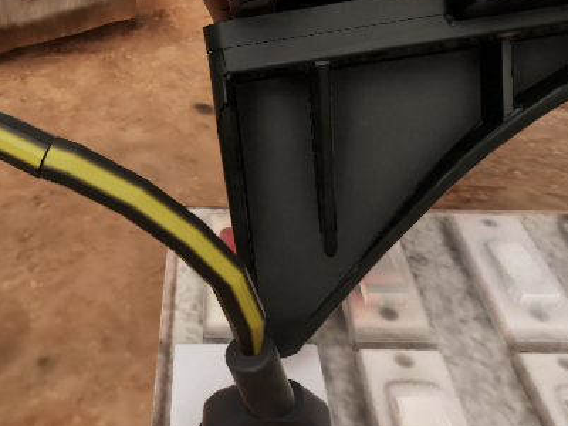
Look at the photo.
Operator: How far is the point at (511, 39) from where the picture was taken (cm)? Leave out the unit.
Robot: 12.2
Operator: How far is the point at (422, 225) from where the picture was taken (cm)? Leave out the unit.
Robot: 21.9
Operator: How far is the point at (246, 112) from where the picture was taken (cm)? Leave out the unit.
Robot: 13.3
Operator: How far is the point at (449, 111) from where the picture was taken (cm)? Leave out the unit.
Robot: 13.5
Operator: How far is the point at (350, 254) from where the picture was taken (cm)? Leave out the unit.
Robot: 14.1
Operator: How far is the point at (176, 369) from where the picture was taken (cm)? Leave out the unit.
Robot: 14.8
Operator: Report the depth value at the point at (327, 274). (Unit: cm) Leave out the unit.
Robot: 14.2
